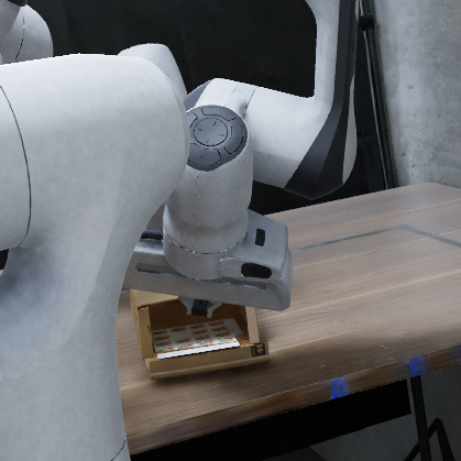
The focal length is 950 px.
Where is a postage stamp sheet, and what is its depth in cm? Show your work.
Pixel: (206, 333)
Opposite edges: (154, 345), (241, 330)
Apparent size = √((241 − 154)² + (345 − 330)²) = 88 px
True size ≈ 11.2 cm
Depth = focal length × true size ÷ apparent size = 950 × 11.2 ÷ 88 = 120.9 cm
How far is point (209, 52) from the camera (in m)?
1.756
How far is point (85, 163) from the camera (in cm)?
54.6
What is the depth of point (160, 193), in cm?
58.9
